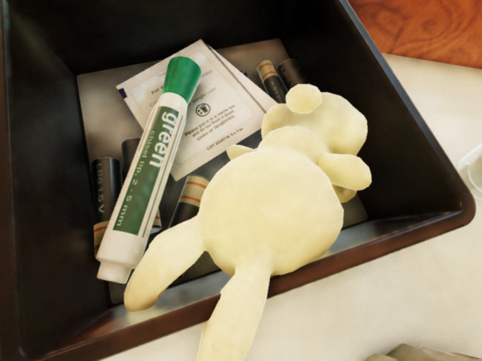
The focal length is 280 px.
the green marker near (144,198) how wide
Use centimeters. Around 1.7 centimeters across.
I need the length of the green marker near (144,198). Use centimeters. It measures roughly 9.0 centimeters.
